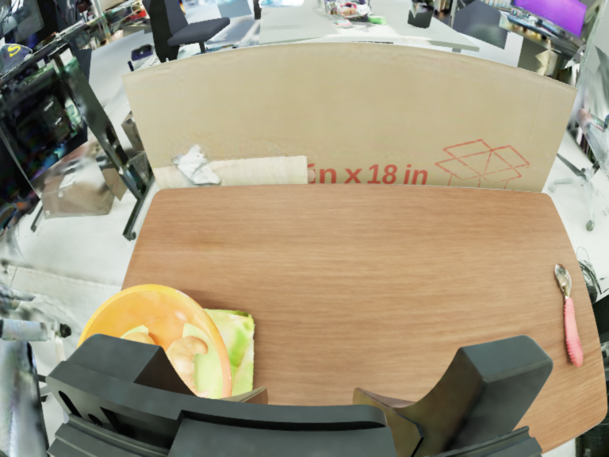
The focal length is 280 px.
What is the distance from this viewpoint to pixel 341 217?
12.33 inches

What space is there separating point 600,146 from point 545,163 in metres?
1.353

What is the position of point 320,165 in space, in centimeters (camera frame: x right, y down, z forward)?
(2.0, -7.9, 34.4)

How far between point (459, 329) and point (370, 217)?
0.510 feet

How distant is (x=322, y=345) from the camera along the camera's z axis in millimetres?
238

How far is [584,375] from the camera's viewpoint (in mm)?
175

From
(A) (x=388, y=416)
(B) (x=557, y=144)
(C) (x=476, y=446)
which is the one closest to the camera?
(C) (x=476, y=446)

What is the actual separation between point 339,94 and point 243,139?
4.91 inches

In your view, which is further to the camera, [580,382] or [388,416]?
[580,382]

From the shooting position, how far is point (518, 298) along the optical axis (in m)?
0.242

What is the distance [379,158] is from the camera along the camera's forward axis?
333 millimetres

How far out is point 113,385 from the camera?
0.032m

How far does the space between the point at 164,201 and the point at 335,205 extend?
8.85 inches

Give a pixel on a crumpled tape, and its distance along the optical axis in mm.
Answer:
(206, 176), 353 mm

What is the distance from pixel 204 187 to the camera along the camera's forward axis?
35.2cm

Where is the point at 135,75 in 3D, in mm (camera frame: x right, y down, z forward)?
(-197, -178, 253)

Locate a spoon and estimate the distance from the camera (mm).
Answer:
(571, 323), 206 mm

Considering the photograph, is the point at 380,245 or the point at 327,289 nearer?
the point at 327,289

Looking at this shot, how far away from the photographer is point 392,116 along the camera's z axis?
0.293 meters
